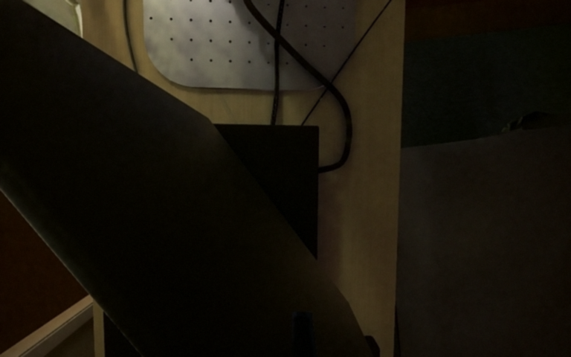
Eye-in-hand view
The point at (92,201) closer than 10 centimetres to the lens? Yes.
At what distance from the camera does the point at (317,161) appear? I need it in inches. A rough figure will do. Roughly 12 inches from the viewpoint.
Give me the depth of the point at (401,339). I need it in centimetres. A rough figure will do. Depth: 118 centimetres.
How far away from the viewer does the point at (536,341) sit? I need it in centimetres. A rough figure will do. Looks like 94 centimetres.
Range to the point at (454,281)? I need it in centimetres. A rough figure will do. 90 centimetres or so.
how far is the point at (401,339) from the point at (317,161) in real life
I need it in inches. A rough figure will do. 60 inches
